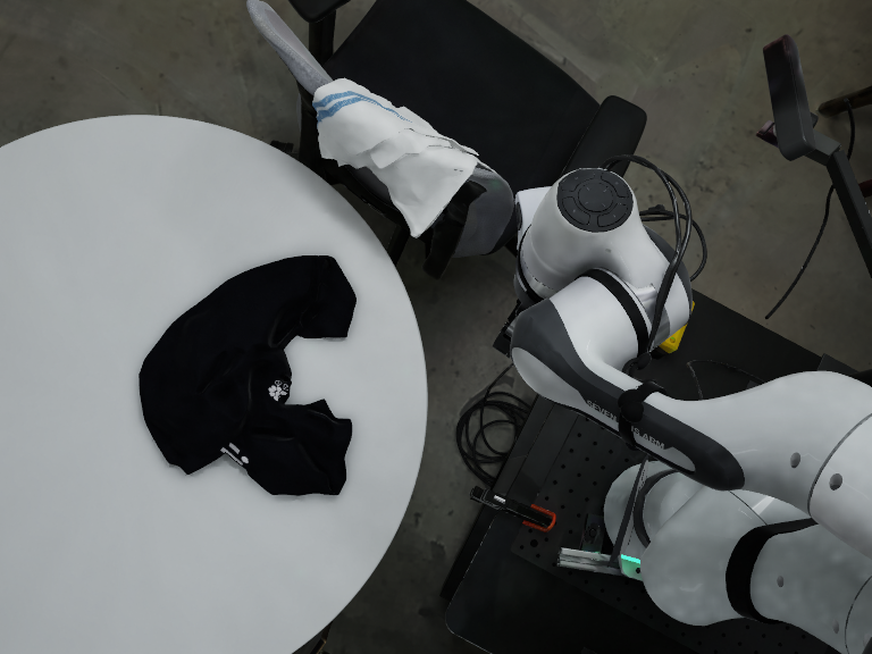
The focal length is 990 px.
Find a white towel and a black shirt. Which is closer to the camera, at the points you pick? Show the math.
White towel: at (365, 137), depth ≈ 130.0 cm
Black shirt: at (191, 407), depth ≈ 143.5 cm
Comparison: 130.0 < 143.5
Closer: white towel
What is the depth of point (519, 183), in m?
1.900
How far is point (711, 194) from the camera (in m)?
2.366
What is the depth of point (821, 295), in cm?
234.3
